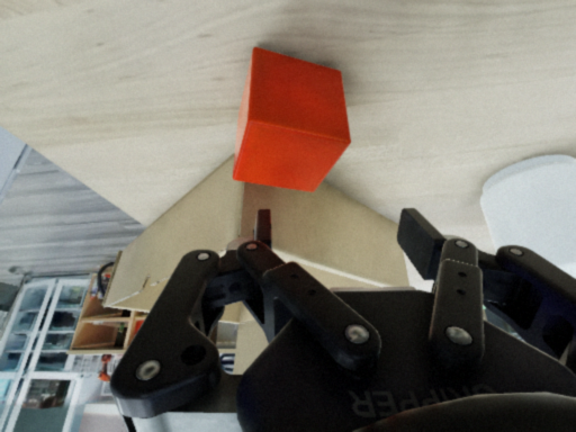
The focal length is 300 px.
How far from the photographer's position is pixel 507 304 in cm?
12.0

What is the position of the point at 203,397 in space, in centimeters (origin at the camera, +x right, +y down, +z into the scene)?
(-2.1, 4.4, 7.2)

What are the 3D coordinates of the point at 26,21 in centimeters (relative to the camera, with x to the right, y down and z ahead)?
(-12.8, -9.5, 14.5)

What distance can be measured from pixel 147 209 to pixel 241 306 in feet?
0.90

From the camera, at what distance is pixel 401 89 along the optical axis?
0.18 m

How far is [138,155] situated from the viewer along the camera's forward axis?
0.779ft

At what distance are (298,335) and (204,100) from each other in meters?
0.16

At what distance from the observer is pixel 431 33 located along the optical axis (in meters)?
0.15

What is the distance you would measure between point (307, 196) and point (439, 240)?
12.9cm

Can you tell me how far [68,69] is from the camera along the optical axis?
6.62 inches

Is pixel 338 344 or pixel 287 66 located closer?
pixel 338 344

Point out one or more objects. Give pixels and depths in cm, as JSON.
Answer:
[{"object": "red cube block", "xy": [288, 116], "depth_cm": 13.9}]

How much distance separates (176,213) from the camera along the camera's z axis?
291 mm

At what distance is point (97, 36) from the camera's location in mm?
151

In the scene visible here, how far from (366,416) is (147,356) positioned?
0.170ft

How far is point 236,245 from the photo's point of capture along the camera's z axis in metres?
0.13

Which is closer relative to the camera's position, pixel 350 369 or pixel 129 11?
pixel 350 369

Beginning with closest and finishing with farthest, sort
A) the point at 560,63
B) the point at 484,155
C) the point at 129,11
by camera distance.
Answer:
the point at 129,11 → the point at 560,63 → the point at 484,155
